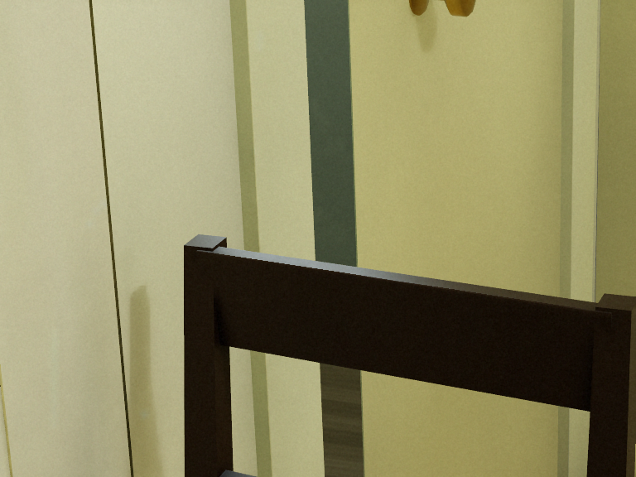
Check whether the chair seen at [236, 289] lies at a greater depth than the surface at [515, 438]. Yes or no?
No

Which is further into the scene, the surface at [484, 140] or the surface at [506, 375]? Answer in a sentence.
The more distant is the surface at [484, 140].

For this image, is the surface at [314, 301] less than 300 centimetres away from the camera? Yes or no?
Yes

